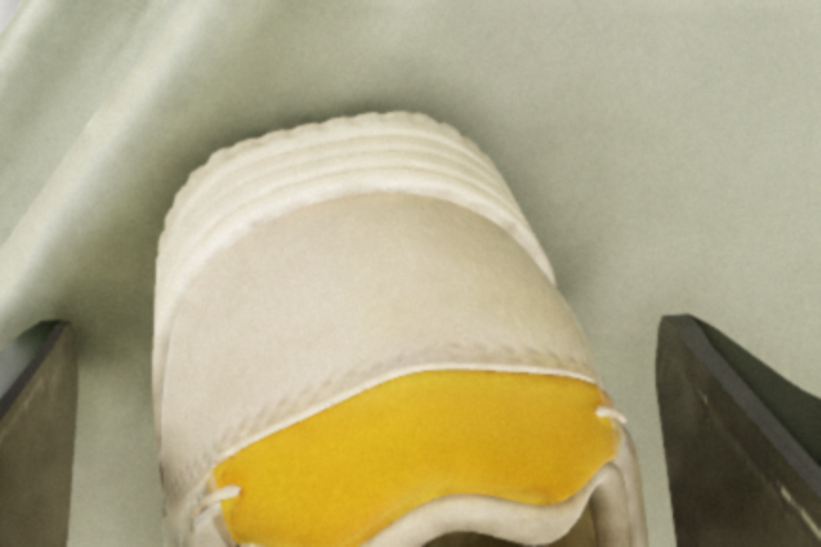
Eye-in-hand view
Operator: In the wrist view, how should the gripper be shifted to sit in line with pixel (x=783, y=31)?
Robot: Right 6.1 centimeters / up 5.3 centimeters.
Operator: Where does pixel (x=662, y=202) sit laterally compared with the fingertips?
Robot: Right 4.7 centimeters.
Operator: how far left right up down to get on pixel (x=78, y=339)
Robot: Left 4.5 centimeters / up 0.8 centimeters.
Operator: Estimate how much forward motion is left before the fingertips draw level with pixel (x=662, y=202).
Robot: 1.9 centimeters.
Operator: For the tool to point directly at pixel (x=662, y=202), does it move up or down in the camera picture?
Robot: Up.
